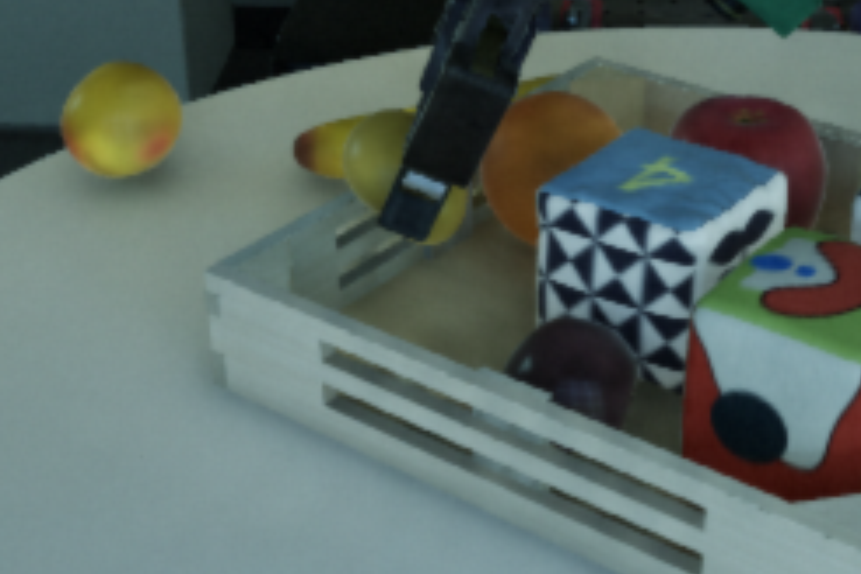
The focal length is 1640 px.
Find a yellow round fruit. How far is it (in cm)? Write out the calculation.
Location: (99, 113)
Edge pixels: (79, 164), (164, 78)
Size in pixels = √((164 − 79)² + (164 − 78)²) = 121 px
Physical size ≈ 6.0 cm
Depth = focal length × physical size / size in pixels = 1640 × 6.0 / 121 = 81.3 cm
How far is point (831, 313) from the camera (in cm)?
58.4
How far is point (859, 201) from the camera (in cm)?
67.4
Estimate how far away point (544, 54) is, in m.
1.010
